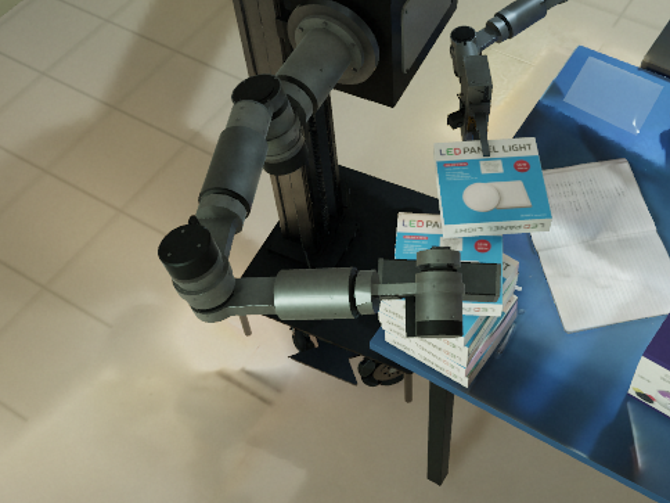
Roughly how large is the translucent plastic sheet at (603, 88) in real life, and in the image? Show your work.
Actual span ~ 18.7 cm
Endpoints: (577, 76), (650, 111)
Apparent span = sqrt((650 - 577)**2 + (111 - 76)**2) = 81 px
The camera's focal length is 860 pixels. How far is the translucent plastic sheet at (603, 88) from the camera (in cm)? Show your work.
Depth = focal length * actual span / apparent span = 860 * 18.7 / 81 = 198.5 cm
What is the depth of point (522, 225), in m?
1.408
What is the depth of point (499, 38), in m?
1.709
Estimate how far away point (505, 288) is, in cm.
146.7
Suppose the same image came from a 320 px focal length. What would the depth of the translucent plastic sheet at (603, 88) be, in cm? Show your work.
Depth = focal length * actual span / apparent span = 320 * 18.7 / 81 = 73.9 cm
